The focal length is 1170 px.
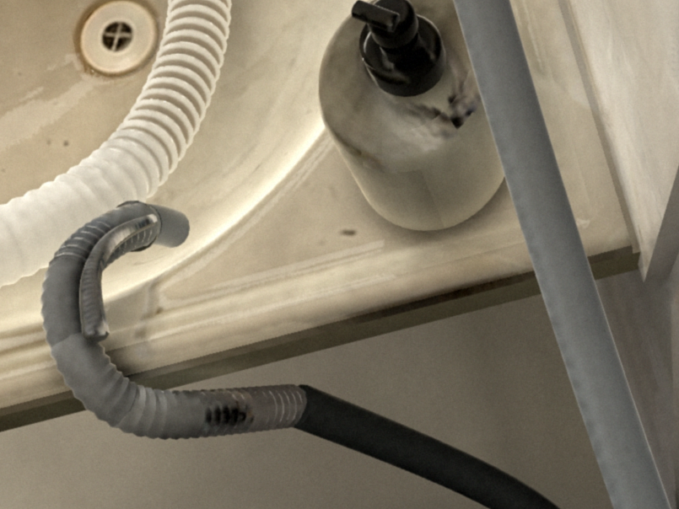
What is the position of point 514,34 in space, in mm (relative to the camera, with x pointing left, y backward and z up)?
(-48, -317, 60)

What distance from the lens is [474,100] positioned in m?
0.433

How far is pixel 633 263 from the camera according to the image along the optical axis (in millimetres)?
516

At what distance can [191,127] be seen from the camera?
0.693 meters

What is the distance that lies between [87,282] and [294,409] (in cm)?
13.3

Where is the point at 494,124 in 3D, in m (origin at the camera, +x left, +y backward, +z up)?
(-0.042, -0.319, 0.036)

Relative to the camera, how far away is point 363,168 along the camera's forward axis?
1.488 ft

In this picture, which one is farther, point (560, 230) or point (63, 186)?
point (63, 186)

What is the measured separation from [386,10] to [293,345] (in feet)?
0.623

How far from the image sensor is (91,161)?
646 mm

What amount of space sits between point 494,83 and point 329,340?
0.782 ft

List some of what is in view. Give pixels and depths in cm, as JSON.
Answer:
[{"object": "dark grey drain hose", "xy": [110, 393], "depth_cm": 50.2}]

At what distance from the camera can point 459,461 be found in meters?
0.660

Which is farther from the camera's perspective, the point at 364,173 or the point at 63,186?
the point at 63,186

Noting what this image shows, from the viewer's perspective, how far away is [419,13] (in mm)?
435

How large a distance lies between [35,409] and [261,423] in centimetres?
10.7

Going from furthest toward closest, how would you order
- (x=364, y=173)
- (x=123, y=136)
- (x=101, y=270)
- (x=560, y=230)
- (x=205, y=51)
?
(x=205, y=51)
(x=123, y=136)
(x=101, y=270)
(x=364, y=173)
(x=560, y=230)

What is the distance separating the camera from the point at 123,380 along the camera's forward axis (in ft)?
1.674
